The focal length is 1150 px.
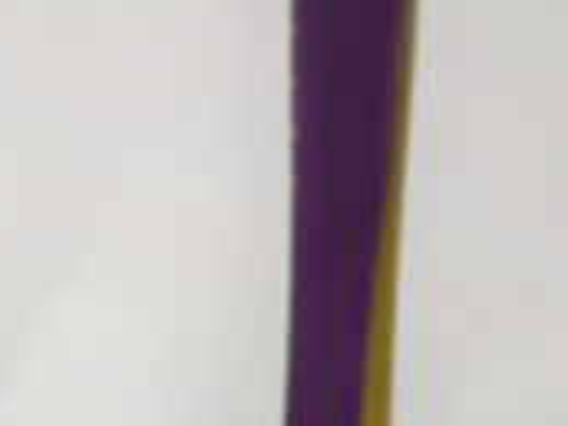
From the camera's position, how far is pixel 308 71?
0.331 ft

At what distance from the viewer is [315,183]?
10.2 cm

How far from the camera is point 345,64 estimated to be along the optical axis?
9.9 centimetres

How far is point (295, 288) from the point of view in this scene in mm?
104

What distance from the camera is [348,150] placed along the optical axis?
10.0 centimetres

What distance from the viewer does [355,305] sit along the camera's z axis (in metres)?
0.102

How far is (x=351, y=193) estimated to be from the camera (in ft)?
0.330

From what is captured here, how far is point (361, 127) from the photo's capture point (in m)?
0.100

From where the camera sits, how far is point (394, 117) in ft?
0.332
